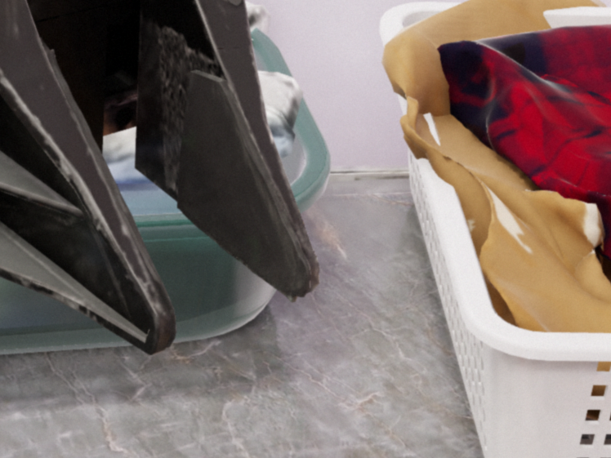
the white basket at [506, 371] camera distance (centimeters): 80
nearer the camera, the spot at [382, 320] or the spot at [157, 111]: spot at [157, 111]
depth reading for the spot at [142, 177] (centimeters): 93
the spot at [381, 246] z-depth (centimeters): 105
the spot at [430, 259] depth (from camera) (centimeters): 102
